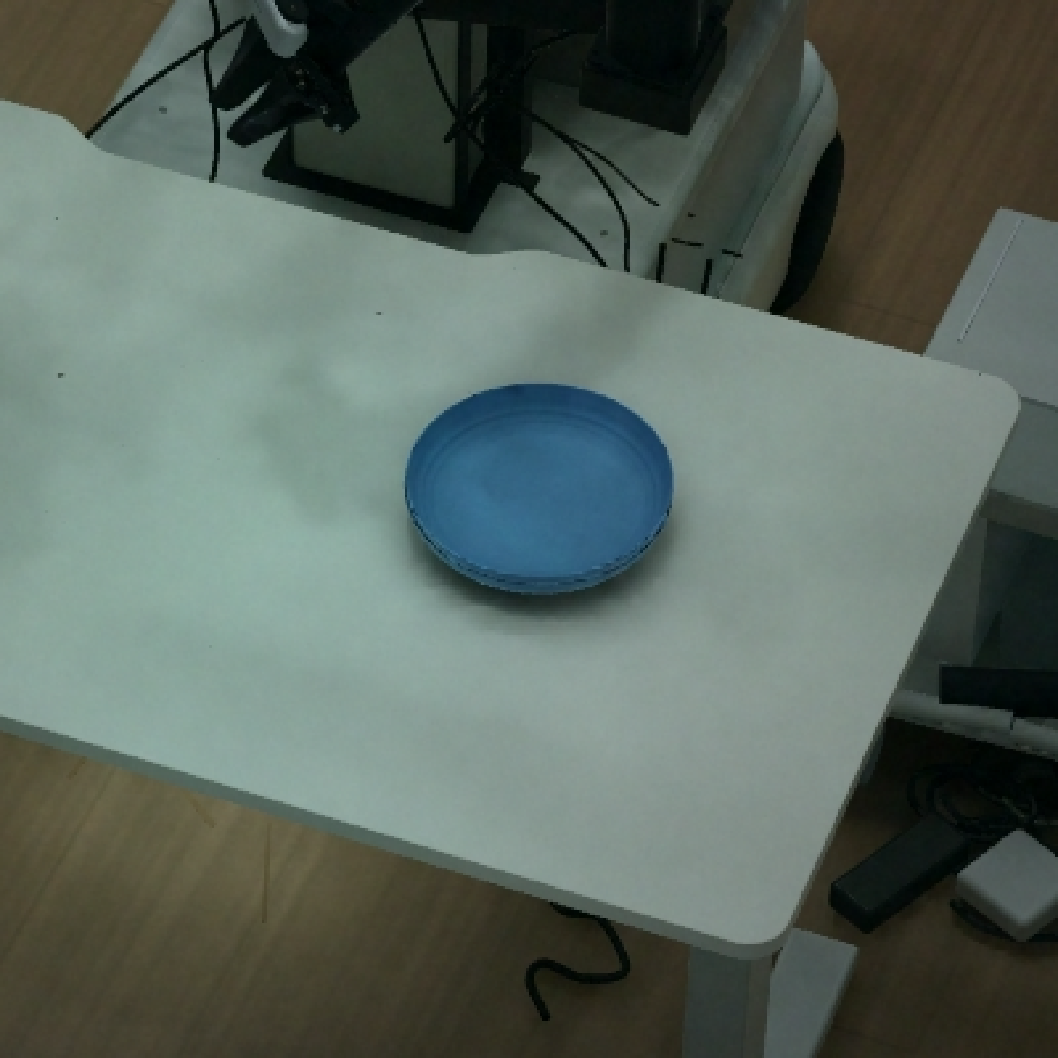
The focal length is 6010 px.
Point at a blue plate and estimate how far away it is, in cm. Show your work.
Location: (591, 506)
Edges: (405, 484), (674, 484)
Span in the image = 674 - 405 = 269 px
True span ≈ 20.0 cm
Distance from the camera = focal length · true span / span in the image = 6010 · 20.0 / 269 = 446.8 cm
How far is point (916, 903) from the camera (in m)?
5.199
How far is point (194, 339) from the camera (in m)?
4.624
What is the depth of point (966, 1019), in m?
5.112
